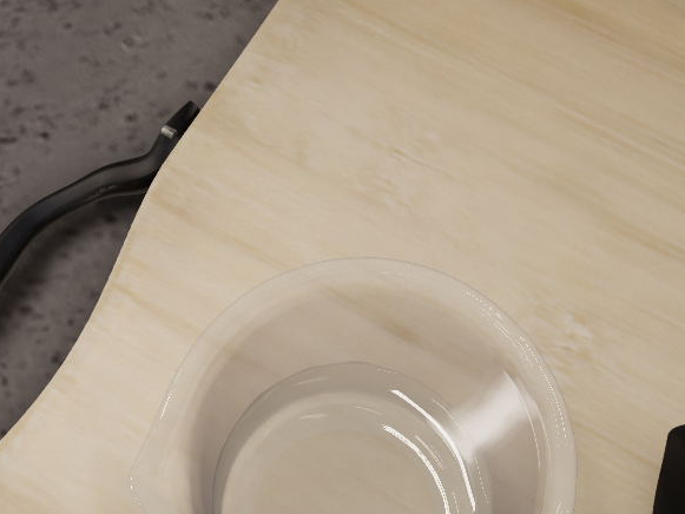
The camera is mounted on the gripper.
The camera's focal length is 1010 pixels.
Prompt: What's the camera's distance to the spot at (659, 255), in inches? Reply in plain English.
Response: Estimated at 7.7 in.

Prompt: Range to the clear glass beaker seen at (392, 478), in inches? Reply in plain English.
Response: Estimated at 6.1 in.

Prompt: Depth reading at the spot at (684, 495), in inches? Reply in plain English.
Response: I'd estimate 4.6 in.

Prompt: closest to cam between the spot at (28, 433) and the spot at (52, 51)? Reply in plain English.
Response: The spot at (28, 433).

Prompt: i need the depth for the spot at (506, 124)
I need it in inches. Reply in plain English.
Response: 8.1 in.

Prompt: What depth does the camera see the spot at (242, 228) at, in inches? Reply in plain English.
Response: The spot at (242, 228) sits about 7.7 in away.

Prompt: At what distance from the camera does the spot at (512, 117) appear, in inches? Reply in plain English.
Response: It's 8.1 in away.

